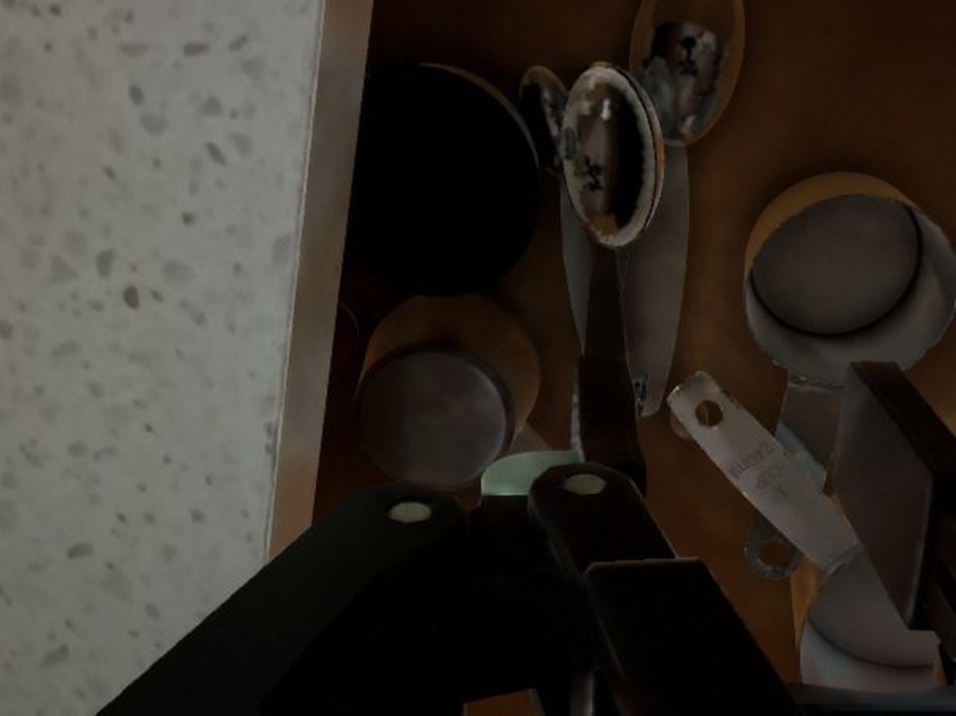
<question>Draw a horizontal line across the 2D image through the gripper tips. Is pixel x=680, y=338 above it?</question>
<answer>Yep</answer>
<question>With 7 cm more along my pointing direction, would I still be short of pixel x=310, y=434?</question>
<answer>Nope</answer>
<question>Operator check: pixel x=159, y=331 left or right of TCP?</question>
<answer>Left</answer>
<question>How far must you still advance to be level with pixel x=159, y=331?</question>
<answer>About 1.9 cm</answer>
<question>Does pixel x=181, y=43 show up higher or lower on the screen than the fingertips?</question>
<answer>Higher</answer>
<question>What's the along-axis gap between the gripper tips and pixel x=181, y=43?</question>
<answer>About 1.8 cm</answer>
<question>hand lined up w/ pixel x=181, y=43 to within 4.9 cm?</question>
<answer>Nope</answer>
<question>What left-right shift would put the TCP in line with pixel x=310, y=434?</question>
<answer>7.1 cm left</answer>
